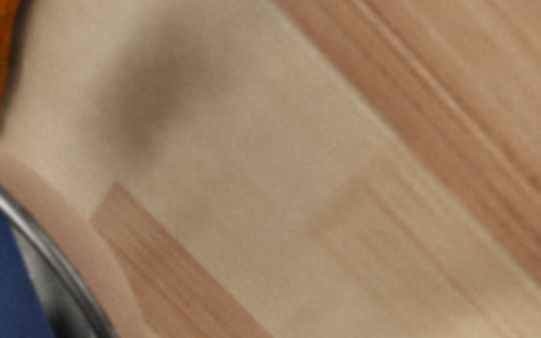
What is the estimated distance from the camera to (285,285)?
0.450 ft

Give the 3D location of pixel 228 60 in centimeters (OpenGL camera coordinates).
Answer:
(-0.9, 2.2, -12.4)

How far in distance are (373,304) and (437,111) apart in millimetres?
46

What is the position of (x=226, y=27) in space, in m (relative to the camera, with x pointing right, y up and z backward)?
(-0.009, 0.028, -0.122)

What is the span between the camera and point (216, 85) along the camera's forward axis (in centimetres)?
12.7

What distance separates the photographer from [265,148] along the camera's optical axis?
5.02 inches

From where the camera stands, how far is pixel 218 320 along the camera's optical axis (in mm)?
149

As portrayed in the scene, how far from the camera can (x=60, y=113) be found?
0.146 m

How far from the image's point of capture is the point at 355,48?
0.373 ft

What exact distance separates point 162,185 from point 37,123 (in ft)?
0.124

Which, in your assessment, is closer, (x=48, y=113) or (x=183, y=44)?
(x=183, y=44)

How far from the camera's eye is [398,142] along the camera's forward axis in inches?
4.57

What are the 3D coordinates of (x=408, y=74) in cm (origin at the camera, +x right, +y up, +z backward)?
(2.6, 1.7, -11.1)

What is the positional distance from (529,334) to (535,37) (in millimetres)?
60

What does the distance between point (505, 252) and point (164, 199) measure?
79 millimetres

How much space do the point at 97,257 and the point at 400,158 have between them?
0.208 feet

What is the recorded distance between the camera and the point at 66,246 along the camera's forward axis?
77 mm

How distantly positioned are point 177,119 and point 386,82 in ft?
0.158

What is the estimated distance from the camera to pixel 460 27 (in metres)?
0.106
